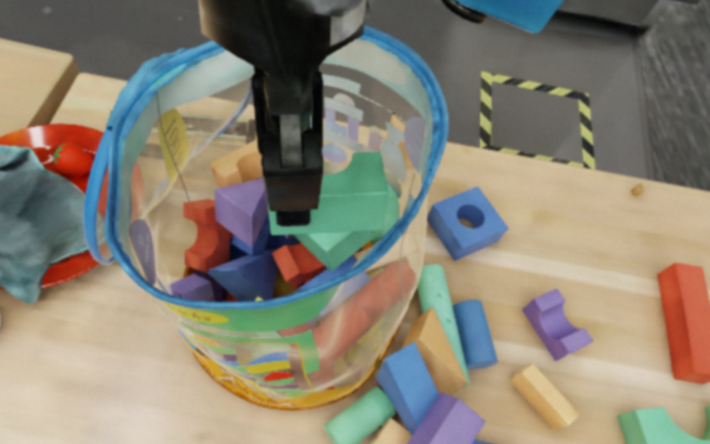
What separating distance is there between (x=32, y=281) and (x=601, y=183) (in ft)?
2.627

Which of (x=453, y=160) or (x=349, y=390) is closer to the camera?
(x=349, y=390)

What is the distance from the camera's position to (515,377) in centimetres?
60.6

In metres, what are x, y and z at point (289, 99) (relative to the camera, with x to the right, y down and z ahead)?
(-0.030, -0.054, 0.228)

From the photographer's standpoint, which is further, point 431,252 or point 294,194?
point 431,252

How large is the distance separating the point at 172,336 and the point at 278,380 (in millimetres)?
198

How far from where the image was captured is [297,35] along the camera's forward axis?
0.209 metres

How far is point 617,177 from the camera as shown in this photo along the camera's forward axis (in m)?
0.810

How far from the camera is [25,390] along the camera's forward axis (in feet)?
1.782

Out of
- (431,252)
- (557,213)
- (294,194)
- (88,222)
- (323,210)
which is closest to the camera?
(294,194)

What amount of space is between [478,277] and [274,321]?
0.408 metres

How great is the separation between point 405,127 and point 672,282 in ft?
1.442

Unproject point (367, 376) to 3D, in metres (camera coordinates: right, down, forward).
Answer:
(0.013, 0.183, 0.588)

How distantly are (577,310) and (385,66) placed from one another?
41.8 cm

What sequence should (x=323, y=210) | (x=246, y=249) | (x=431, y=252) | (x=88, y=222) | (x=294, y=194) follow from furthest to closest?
(x=431, y=252)
(x=246, y=249)
(x=88, y=222)
(x=323, y=210)
(x=294, y=194)

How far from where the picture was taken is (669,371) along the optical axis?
0.654m

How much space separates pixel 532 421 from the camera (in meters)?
0.599

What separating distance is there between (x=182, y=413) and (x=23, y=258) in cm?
25.6

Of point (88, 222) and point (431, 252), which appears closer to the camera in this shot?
point (88, 222)

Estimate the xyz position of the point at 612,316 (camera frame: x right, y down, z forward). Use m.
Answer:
(0.339, 0.127, 0.685)

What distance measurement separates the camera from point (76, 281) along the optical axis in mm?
616

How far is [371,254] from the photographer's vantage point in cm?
35.4

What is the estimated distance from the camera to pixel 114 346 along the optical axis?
1.906ft
